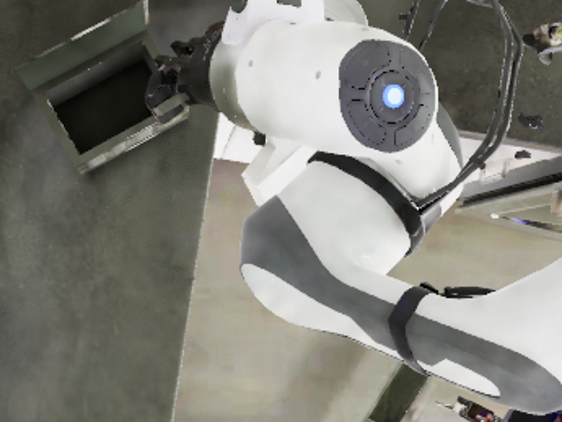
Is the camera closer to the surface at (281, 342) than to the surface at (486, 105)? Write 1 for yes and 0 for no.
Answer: 0
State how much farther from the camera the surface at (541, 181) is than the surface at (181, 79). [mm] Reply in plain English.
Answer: It's 540 mm farther away.
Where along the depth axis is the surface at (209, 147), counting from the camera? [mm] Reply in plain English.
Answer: Roughly 1000 mm from the viewpoint.
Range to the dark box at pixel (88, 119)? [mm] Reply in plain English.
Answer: I'd say 980 mm.
